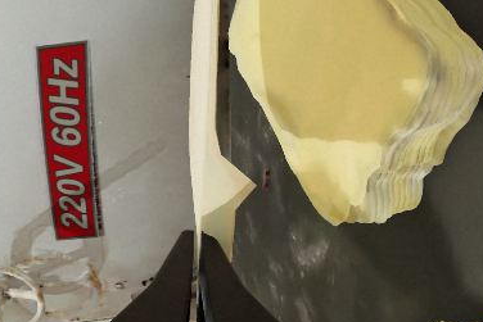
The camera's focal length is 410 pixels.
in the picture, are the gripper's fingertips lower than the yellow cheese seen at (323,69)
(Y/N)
Y
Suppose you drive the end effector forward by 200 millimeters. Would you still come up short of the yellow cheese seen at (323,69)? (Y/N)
N
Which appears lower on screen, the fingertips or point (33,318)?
Point (33,318)
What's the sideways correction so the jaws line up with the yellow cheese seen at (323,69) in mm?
Right 57 millimeters
